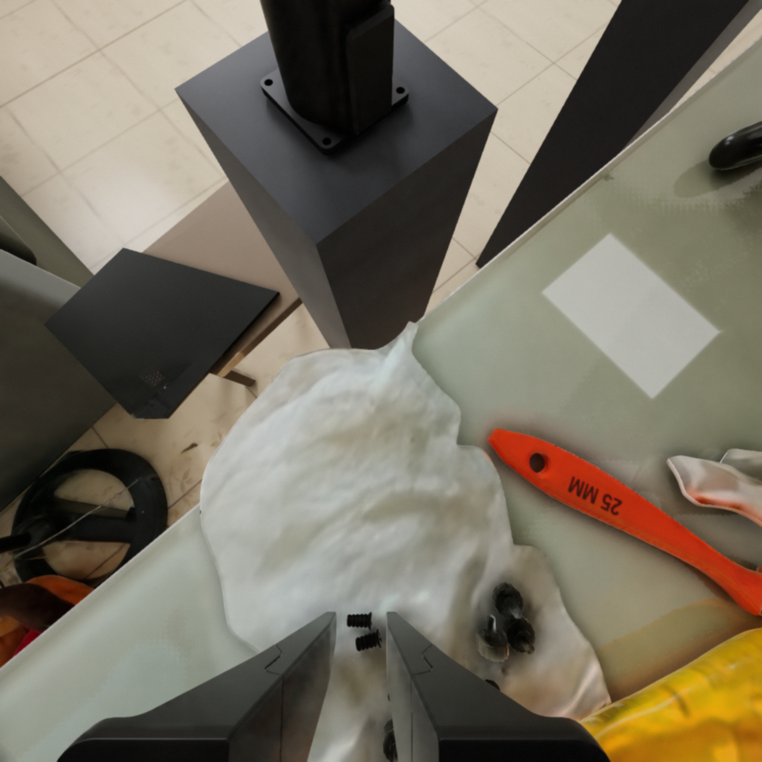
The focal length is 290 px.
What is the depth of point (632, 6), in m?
0.406
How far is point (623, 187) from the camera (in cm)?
16.0
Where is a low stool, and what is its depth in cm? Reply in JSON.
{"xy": [226, 225], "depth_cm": 57.6}
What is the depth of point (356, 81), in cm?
13.6
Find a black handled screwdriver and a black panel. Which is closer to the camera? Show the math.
Black handled screwdriver: at (737, 153), depth ≈ 14.7 cm
Black panel: at (164, 330), depth ≈ 52.6 cm
Depths: 14.7 < 52.6
Closer: black handled screwdriver
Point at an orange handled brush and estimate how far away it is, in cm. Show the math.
Location: (591, 490)
Opposite edges: (622, 530), (642, 497)
Size in pixels = √((642 - 622)² + (530 - 497)²) = 39 px
True size ≈ 1.7 cm
Depth = focal length × true size / size in pixels = 290 × 1.7 / 39 = 12.6 cm
